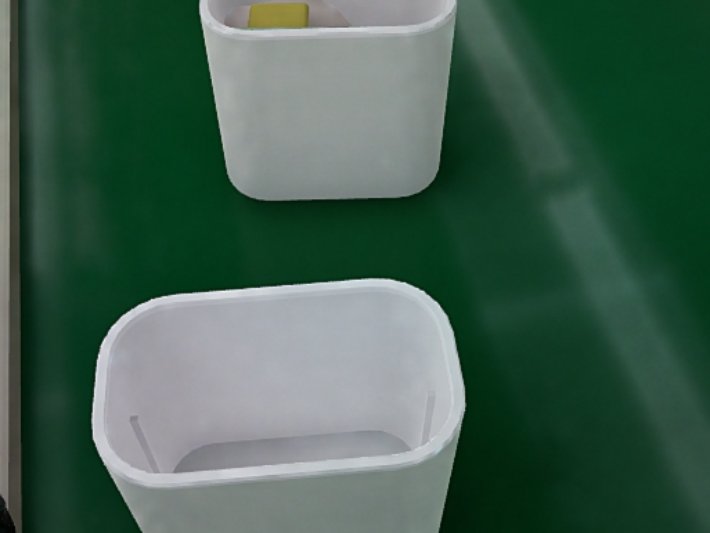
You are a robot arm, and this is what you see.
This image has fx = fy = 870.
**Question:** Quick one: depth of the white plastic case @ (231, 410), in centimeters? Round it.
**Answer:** 14 centimeters.

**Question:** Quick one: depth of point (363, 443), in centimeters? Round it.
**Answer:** 14 centimeters.

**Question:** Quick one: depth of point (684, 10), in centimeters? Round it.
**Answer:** 22 centimeters.

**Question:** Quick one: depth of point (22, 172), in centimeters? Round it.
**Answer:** 18 centimeters.

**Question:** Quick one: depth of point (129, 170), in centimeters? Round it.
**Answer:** 18 centimeters.

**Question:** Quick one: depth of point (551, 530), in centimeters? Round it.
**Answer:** 14 centimeters.

